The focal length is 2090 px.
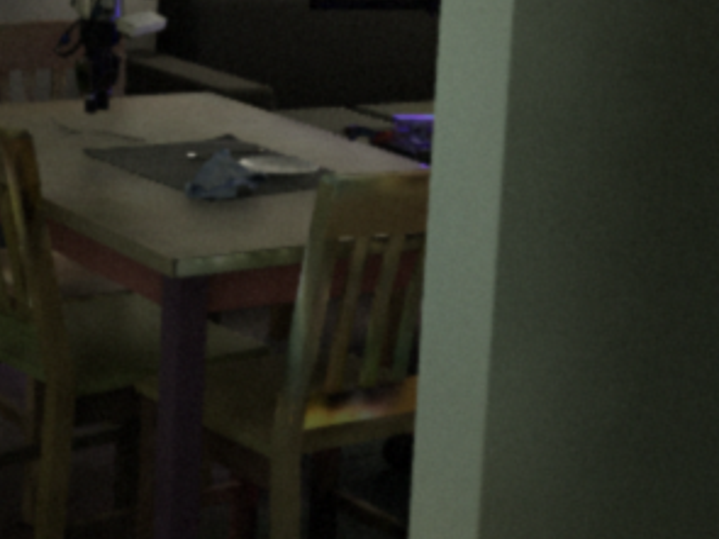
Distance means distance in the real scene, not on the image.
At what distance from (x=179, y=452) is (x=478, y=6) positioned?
1252mm

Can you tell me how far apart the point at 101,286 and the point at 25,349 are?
0.593 meters

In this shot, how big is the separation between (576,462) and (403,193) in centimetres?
86.7

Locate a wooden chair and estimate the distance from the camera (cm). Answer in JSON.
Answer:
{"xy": [118, 342], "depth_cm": 368.2}

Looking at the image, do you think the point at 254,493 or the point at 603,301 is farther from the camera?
the point at 254,493

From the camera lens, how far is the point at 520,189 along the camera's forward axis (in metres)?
2.117

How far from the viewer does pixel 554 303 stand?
7.157 ft

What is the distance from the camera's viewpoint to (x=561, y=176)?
214.6 cm

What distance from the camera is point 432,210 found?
220.1 cm

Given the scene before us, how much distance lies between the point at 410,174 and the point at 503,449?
91.7cm

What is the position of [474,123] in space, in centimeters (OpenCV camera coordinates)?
(11.7, -14.9, 212.7)

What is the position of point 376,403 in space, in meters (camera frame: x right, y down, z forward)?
(0.026, 0.205, 3.219)

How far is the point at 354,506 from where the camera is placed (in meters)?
3.673

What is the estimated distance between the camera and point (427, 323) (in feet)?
7.312

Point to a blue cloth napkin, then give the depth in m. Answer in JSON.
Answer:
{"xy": [218, 169], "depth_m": 3.461}

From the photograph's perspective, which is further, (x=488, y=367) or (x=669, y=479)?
(x=669, y=479)

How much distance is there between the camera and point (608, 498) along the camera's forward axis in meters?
2.295

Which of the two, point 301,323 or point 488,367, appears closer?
point 488,367

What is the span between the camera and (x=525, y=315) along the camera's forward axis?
216.2 cm
